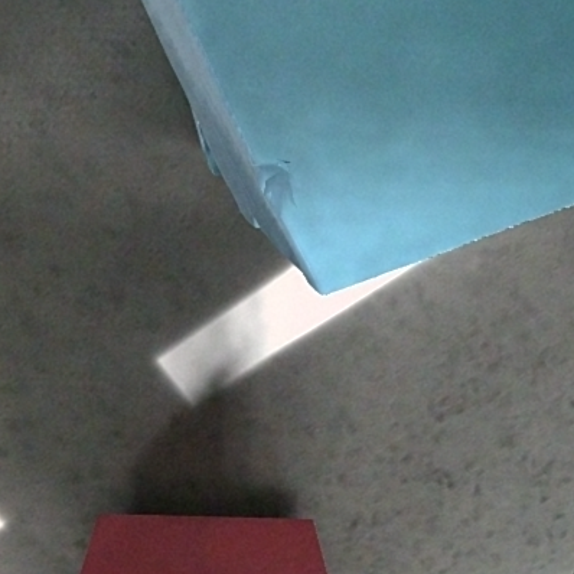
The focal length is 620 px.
Depth-wise, which is further back, the surface at column 476, row 459 or the surface at column 55, row 215? The surface at column 476, row 459.
From the camera, how far is the surface at column 3, row 222? Round it. 15 centimeters.
i need the depth for the surface at column 214, row 351
Round it. 17 centimeters.
the depth at the surface at column 139, row 322? Round it. 16 centimeters.
Measure how far the surface at column 214, row 351 and the surface at column 55, row 215 are from each other. Round it. 5 centimeters.
If you stretched a string from the surface at column 371, row 375 straight to the surface at column 476, row 459, how long would it be? Round it. 4 centimeters.
Would you say the surface at column 368, row 453 lies more than 40 centimeters from where the camera is? Nope.
